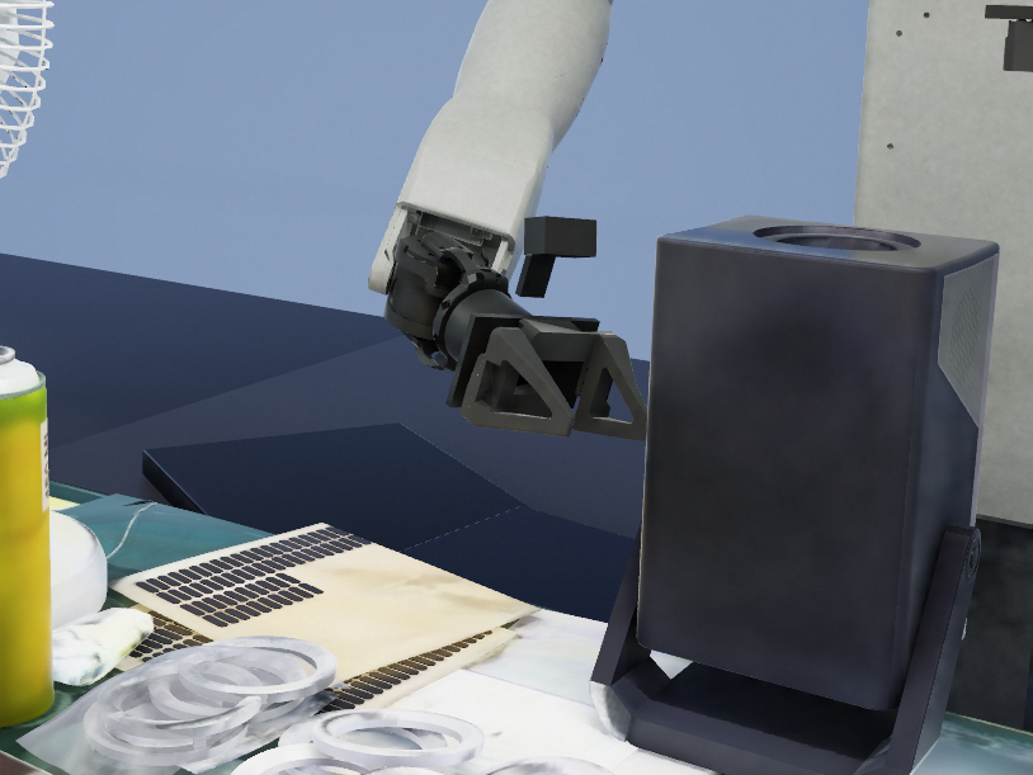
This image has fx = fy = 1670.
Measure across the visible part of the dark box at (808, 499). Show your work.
True span ~ 17.9 cm
Opposite edges: (644, 475), (974, 525)
Span in pixels = sqrt((974 - 644)**2 + (525 - 475)**2) = 334 px
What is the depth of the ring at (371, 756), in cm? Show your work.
True span ~ 8.4 cm
Opposite edges: (312, 738), (484, 738)
Span in pixels = 484 - 312 = 172 px
Depth = focal length * true span / span in pixels = 1670 * 8.4 / 172 = 81.6 cm
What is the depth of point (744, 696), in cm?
90.0
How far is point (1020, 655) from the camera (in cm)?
115.7
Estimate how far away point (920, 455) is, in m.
0.80
